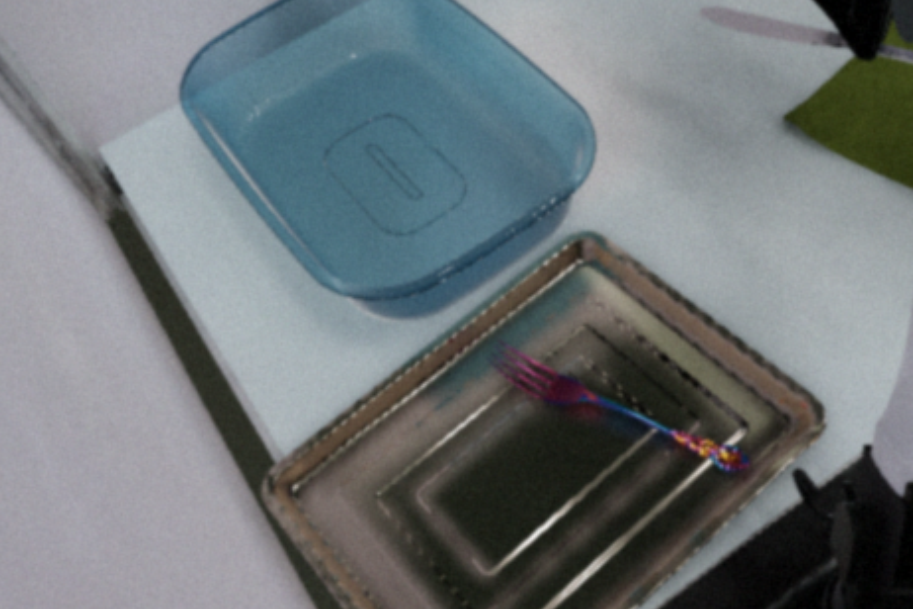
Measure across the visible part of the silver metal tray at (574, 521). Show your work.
True span ≈ 25.8 cm
Edge pixels: (423, 348), (652, 592)
Apparent span = sqrt((652 - 423)^2 + (592 - 348)^2) = 335 px
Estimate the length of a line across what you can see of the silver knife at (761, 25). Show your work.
True span ≈ 11.8 cm
Edge pixels: (699, 12), (847, 45)
Apparent span = sqrt((847 - 699)^2 + (45 - 12)^2) = 152 px
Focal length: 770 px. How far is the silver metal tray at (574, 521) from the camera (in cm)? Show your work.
Distance from the camera = focal length * true span / apparent span = 770 * 25.8 / 335 = 59.3 cm
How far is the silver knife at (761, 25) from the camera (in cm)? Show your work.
Distance from the camera = focal length * true span / apparent span = 770 * 11.8 / 152 = 59.8 cm
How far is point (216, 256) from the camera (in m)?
0.721
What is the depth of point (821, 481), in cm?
54.4
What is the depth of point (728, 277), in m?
0.632
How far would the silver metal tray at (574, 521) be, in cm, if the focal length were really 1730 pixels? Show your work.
Distance from the camera = focal length * true span / apparent span = 1730 * 25.8 / 335 = 133.2 cm
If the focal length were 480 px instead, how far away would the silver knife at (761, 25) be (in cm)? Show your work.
Distance from the camera = focal length * true span / apparent span = 480 * 11.8 / 152 = 37.3 cm
